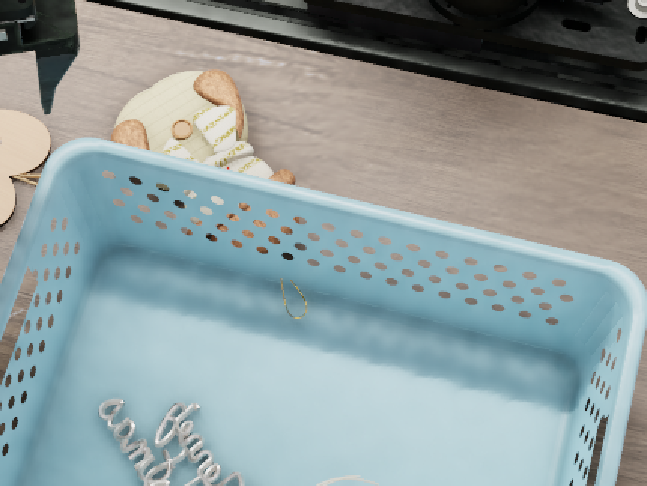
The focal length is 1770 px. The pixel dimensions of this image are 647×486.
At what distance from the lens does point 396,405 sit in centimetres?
91.4

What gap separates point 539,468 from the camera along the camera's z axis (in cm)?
90.1

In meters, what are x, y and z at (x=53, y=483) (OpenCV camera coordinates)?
(-0.137, 0.122, 0.899)

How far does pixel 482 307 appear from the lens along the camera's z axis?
90.7 cm

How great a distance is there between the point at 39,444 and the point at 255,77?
0.786 ft

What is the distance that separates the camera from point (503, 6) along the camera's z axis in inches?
37.53

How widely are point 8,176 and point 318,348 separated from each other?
0.197 meters

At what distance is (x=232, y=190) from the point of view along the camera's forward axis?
87.9 centimetres

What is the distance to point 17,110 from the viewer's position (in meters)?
0.987

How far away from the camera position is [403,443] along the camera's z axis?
90.6 cm

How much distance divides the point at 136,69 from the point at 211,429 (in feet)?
0.712

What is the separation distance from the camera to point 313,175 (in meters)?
0.969

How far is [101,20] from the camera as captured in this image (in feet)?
3.311

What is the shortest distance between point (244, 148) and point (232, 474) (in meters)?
0.178

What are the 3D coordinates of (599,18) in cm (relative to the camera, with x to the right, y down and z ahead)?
(15.0, -12.2, 96.7)

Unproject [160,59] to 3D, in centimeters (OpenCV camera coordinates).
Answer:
(-9.3, -10.4, 99.9)
